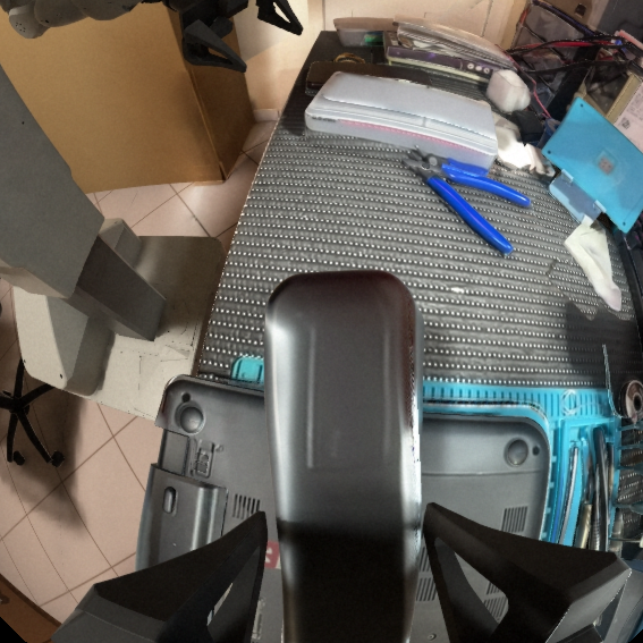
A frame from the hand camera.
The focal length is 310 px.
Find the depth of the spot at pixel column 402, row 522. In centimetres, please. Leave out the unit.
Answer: 9.0
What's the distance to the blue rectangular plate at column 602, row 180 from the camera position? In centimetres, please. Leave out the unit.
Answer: 18.7
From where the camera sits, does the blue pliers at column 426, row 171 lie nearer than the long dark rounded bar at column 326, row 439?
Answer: no
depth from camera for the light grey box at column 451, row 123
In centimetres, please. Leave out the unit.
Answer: 23.0
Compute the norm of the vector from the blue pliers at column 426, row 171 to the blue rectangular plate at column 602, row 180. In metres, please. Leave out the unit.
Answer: 0.183
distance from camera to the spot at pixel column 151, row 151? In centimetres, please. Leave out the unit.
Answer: 102.6
